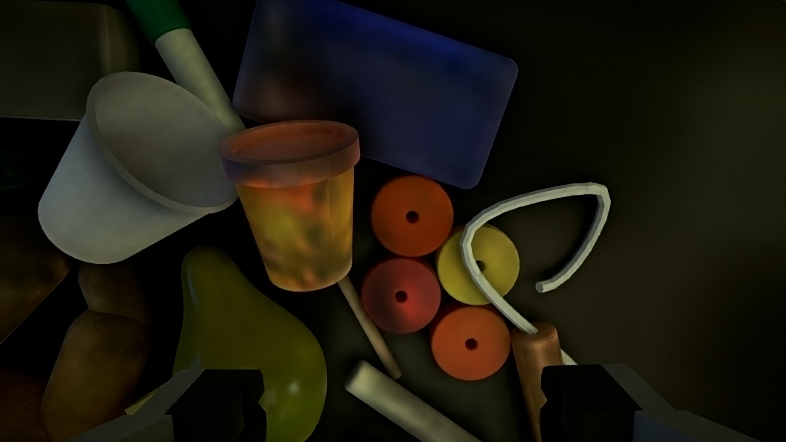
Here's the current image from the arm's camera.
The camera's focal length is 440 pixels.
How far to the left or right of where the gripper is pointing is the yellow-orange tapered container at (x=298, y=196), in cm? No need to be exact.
About 3 centimeters to the left.
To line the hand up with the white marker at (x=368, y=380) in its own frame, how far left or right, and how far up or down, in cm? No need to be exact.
To center the white marker at (x=368, y=380) on the tool axis, the gripper moves 2 centimeters to the left and 6 centimeters down.
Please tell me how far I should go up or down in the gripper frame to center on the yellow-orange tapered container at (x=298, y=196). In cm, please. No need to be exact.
Should be 3 centimeters up.
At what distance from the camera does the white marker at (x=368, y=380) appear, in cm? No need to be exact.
20 centimeters from the camera.
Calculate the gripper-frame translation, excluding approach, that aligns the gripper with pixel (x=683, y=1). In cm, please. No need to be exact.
Approximately 12 centimeters to the right and 11 centimeters up.
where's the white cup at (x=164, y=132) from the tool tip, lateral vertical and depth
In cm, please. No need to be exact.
10 centimeters to the left, 6 centimeters up and 10 centimeters forward, relative to the hand.
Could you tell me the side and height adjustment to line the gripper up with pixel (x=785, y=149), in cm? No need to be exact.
I'd say 17 centimeters to the right and 5 centimeters up.
